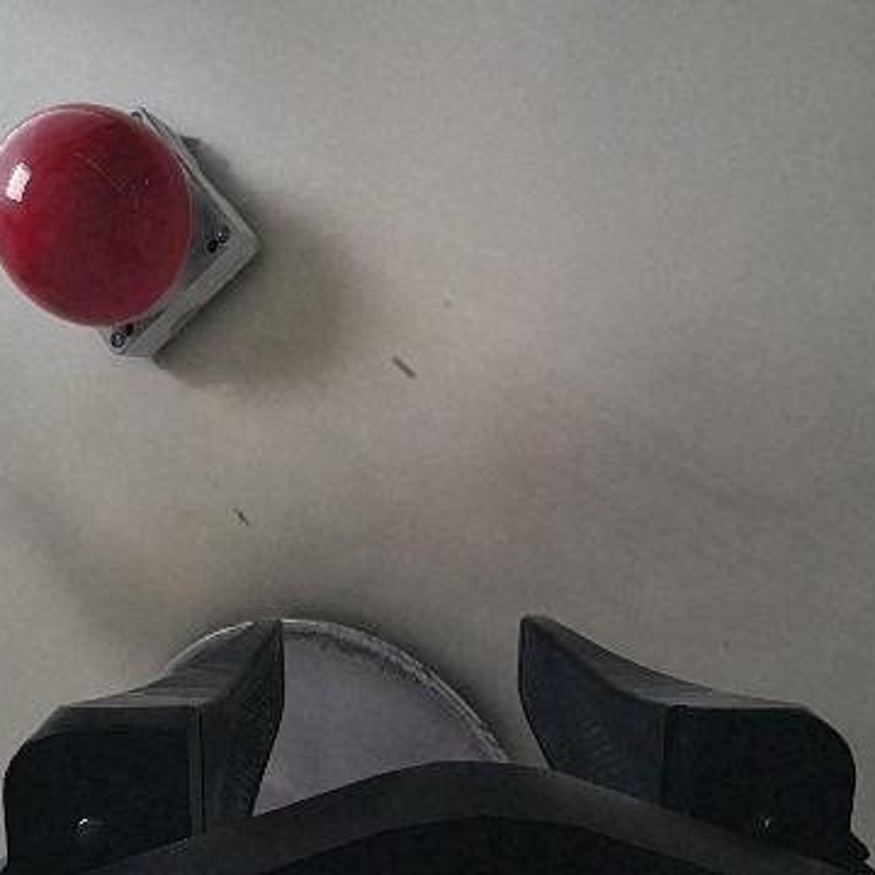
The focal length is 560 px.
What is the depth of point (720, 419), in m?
0.210
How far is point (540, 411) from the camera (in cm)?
22.9
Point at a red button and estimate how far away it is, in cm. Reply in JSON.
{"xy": [139, 239], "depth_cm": 21.3}
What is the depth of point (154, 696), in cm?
8.8
